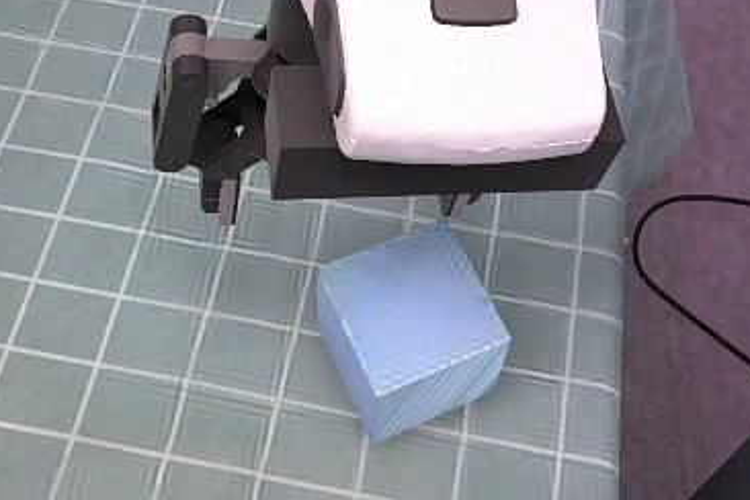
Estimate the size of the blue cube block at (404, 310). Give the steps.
Physical span ~ 9.3 cm
Opposite edges: (375, 245), (449, 409)
Apparent span = sqrt((449 - 375)**2 + (409 - 245)**2) = 180 px
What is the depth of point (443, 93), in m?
0.26
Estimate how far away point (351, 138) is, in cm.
25.6
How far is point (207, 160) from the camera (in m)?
0.40
